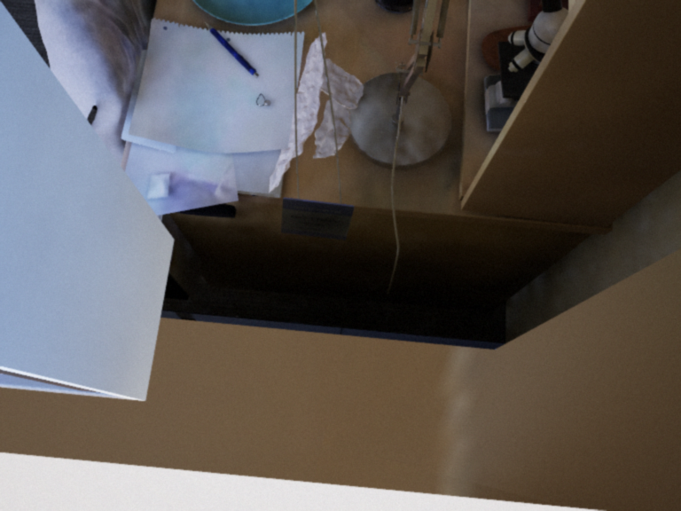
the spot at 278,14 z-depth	111.6 cm.
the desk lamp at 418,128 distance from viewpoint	104.8 cm.
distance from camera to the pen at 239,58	107.4 cm.
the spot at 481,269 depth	137.5 cm.
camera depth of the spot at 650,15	55.4 cm.
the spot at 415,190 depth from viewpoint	104.2 cm.
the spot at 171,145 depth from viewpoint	103.7 cm.
